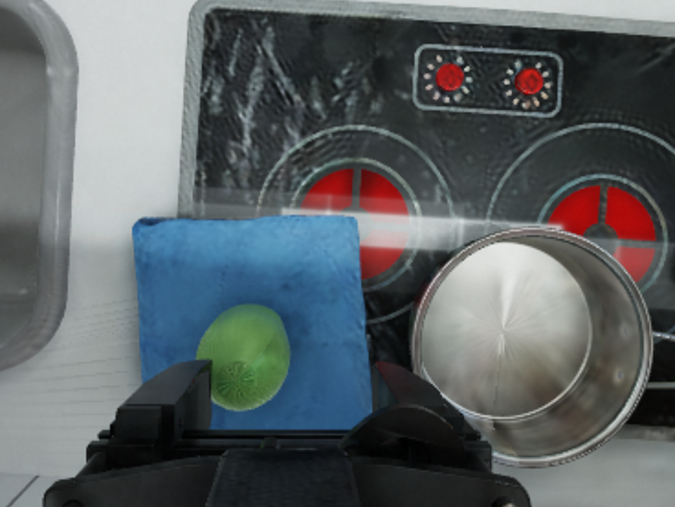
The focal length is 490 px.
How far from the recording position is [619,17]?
231 millimetres

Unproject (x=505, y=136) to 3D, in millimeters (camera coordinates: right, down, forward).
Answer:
(76, -54, 228)

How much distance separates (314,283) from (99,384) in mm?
111

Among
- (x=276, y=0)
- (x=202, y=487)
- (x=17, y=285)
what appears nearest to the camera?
(x=202, y=487)

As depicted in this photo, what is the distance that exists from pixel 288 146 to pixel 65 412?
0.531ft

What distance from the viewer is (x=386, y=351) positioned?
0.760 ft

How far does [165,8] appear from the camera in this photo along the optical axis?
0.21 metres

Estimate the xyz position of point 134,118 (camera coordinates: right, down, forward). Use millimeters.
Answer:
(-94, -62, 215)

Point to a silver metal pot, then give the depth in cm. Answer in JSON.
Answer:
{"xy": [545, 326], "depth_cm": 23.6}

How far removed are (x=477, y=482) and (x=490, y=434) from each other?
12.8 cm

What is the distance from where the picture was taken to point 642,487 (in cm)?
25.3

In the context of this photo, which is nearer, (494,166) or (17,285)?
(494,166)

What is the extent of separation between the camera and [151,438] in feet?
0.38

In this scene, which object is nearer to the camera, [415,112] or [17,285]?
[415,112]

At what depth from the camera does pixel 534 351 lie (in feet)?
0.78

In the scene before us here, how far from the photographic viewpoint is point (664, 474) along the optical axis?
0.25 metres

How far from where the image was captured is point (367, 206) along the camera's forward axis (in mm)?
225

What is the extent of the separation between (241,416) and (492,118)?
176 mm
